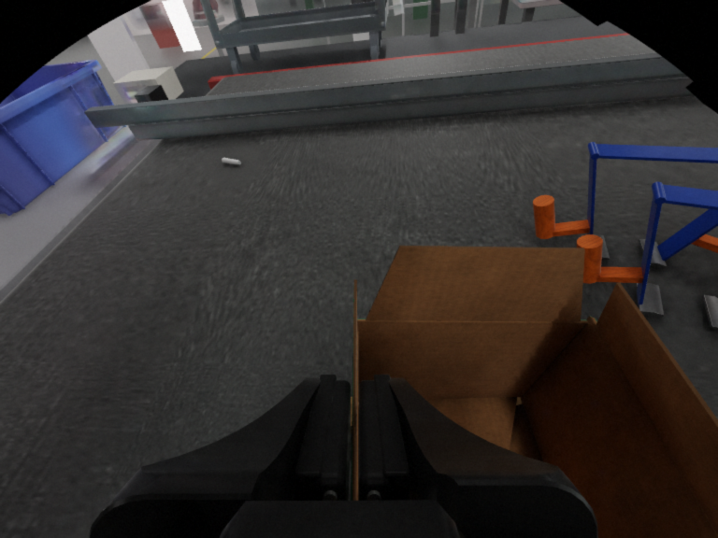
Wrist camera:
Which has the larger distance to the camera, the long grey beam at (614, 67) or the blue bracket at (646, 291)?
the long grey beam
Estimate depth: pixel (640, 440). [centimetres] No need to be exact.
16 cm
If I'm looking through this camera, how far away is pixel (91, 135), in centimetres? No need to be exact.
95 cm
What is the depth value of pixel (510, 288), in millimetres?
173 mm
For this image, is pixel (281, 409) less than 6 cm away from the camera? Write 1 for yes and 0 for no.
0
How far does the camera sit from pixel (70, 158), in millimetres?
894 mm
